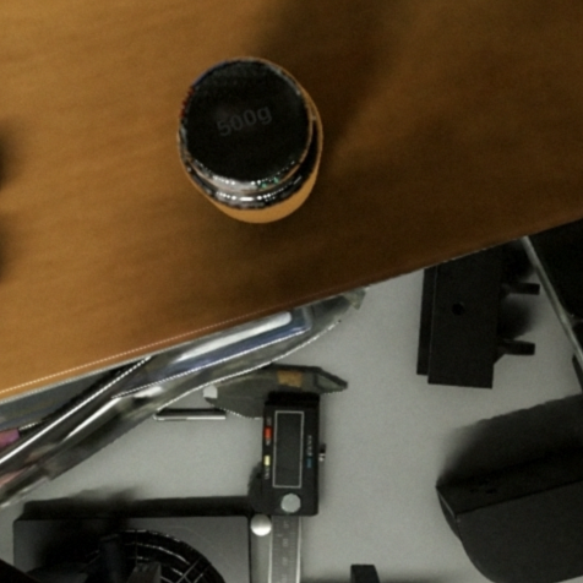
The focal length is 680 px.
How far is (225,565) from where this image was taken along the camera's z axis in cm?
36.1

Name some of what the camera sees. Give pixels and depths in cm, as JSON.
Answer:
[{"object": "black bracket", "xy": [467, 328], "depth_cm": 33.3}, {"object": "digital caliper", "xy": [285, 410], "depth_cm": 35.6}, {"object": "calibration weight", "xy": [250, 165], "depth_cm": 15.8}, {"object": "black rounded block", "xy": [522, 528], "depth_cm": 32.5}]

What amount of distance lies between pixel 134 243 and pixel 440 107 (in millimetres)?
107

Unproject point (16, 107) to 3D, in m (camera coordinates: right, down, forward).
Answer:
(-0.088, -0.059, 0.218)

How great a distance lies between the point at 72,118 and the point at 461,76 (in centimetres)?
12.5

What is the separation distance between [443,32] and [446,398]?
0.210 m

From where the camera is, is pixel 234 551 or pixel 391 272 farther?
pixel 234 551

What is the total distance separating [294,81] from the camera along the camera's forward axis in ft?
0.520

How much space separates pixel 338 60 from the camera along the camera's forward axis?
217 mm

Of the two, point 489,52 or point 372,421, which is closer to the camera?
point 489,52

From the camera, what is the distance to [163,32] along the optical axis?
217 mm

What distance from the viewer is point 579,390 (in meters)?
0.369

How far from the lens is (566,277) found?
1.075 ft

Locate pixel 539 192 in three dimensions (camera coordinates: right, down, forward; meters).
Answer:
(0.079, -0.031, 0.218)

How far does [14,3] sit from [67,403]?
0.192 m

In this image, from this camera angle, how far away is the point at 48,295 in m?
0.220

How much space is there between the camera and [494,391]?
1.211 ft

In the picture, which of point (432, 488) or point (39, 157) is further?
point (432, 488)
